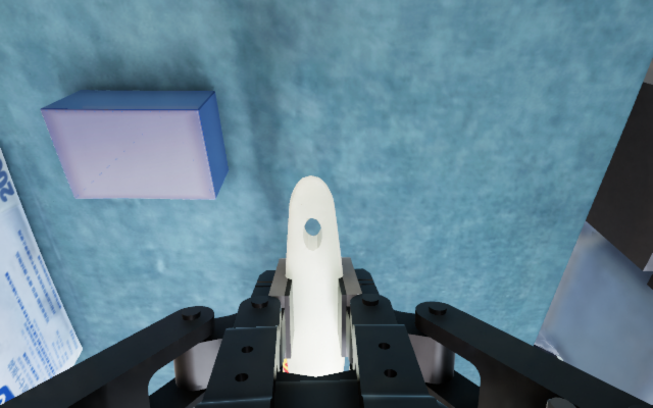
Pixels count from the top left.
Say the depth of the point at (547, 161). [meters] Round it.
about 0.26 m

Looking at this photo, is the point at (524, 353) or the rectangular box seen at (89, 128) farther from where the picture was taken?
the rectangular box seen at (89, 128)

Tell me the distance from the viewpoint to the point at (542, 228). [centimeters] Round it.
about 29 cm

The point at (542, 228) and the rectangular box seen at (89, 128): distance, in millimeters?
about 314 mm

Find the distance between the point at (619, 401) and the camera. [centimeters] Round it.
about 7 cm

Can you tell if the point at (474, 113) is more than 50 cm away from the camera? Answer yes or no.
no

